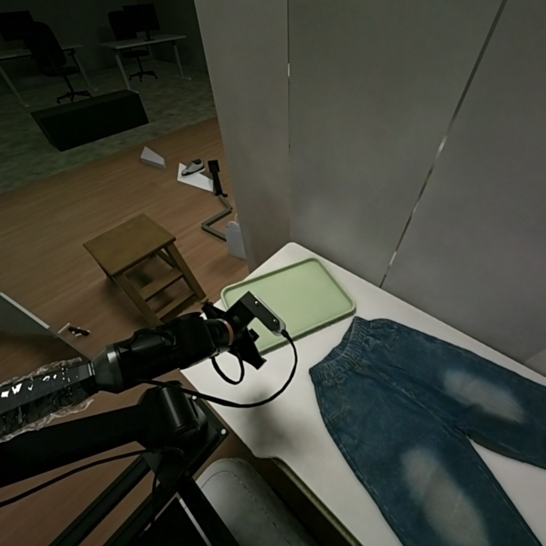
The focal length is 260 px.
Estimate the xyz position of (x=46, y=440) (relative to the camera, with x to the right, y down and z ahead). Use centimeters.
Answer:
(-27.4, 20.2, 31.0)

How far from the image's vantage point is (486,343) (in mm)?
719

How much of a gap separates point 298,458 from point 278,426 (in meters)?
0.074

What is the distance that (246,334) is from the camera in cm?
48.0

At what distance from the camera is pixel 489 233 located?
1.817ft

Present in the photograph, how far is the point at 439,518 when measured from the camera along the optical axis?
483 millimetres

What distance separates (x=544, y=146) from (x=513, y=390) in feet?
1.816

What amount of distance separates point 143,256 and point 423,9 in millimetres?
1394

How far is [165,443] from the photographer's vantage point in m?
0.395

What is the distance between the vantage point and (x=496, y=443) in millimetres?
558

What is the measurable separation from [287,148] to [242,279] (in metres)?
1.138

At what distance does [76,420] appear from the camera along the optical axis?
1.129 feet

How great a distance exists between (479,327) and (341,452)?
0.502 metres

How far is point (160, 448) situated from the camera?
386 millimetres

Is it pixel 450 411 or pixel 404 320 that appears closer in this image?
pixel 450 411

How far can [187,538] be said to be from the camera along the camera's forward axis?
0.469 m

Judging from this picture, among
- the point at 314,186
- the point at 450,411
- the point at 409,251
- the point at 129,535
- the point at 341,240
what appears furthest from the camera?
the point at 341,240

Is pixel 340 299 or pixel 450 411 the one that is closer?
pixel 450 411

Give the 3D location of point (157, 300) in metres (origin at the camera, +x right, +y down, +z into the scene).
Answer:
(-0.774, 0.188, 1.720)

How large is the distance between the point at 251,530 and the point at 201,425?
0.552 metres

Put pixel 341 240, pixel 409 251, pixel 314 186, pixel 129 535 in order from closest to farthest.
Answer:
pixel 129 535, pixel 409 251, pixel 314 186, pixel 341 240

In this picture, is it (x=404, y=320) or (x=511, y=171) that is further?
(x=404, y=320)

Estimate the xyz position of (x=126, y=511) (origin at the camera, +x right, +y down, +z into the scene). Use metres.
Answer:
(-0.588, 0.959, 1.030)
